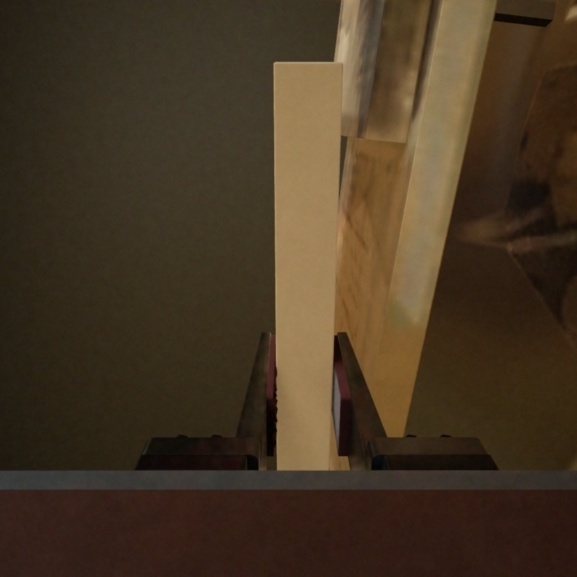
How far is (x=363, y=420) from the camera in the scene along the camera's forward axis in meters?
0.132

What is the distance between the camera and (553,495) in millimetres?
92

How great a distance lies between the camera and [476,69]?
193 millimetres

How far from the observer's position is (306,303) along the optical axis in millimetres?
155

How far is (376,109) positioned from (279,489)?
168mm

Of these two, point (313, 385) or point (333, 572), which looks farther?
point (313, 385)

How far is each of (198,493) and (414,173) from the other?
15.8 centimetres

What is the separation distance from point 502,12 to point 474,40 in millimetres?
1399

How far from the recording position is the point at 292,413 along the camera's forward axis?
0.169 metres

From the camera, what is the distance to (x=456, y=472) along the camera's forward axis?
0.098 m

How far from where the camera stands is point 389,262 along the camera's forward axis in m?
0.229

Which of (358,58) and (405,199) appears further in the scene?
(358,58)

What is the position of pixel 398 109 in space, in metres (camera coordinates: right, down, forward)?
(0.047, -0.076, 0.211)

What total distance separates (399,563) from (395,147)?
0.196 metres

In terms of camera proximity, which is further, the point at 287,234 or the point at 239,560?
the point at 287,234

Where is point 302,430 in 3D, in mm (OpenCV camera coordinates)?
(5, 49, 171)

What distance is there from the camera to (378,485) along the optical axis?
0.094 metres
